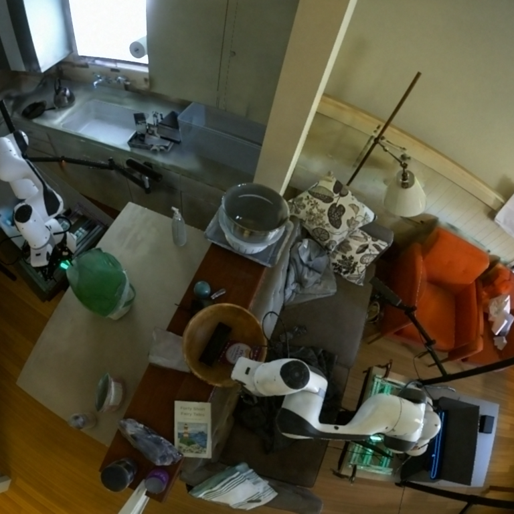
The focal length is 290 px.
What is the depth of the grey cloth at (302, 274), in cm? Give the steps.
True span ≈ 38.5 cm
Edges: (294, 244), (310, 301)
Span in pixels = √((310 − 294)² + (301 − 244)²) = 59 px
Distance from the camera = focal length × true span / span in pixels = 290 × 38.5 / 59 = 189.2 cm
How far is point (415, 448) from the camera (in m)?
0.67
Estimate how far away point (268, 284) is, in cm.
154.0
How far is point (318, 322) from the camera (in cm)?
178.0
